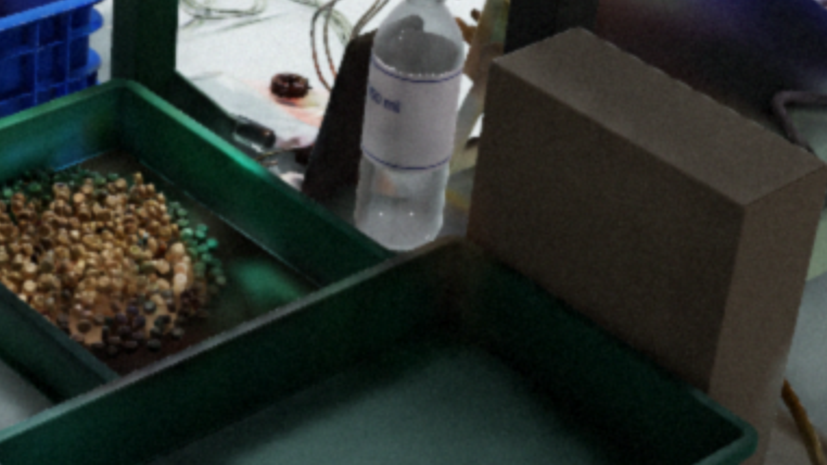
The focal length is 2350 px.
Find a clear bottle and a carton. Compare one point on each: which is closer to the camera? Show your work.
Clear bottle: pixel (415, 192), depth ≈ 169.6 cm
Carton: pixel (710, 253), depth ≈ 127.5 cm
Compare the depths: 127.5 < 169.6
Closer: carton
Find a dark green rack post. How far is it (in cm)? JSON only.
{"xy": [148, 48], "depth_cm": 182.7}
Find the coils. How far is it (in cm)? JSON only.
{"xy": [92, 294], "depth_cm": 161.1}
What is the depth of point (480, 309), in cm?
141.9
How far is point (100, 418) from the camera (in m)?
1.265
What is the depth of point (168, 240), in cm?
167.9
